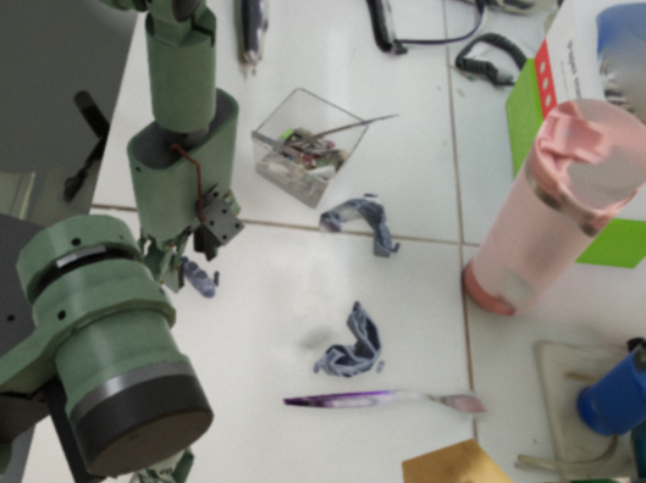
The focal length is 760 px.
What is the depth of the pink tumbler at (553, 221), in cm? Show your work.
True size ≈ 8.3 cm
Opposite edges: (513, 184), (584, 249)
Apparent size = √((584 − 513)² + (249 − 184)²) = 96 px
Depth = focal length × true size / apparent size = 760 × 8.3 / 96 = 65.7 cm
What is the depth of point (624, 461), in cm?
68.9
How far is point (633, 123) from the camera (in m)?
0.594
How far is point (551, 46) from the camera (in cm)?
81.0
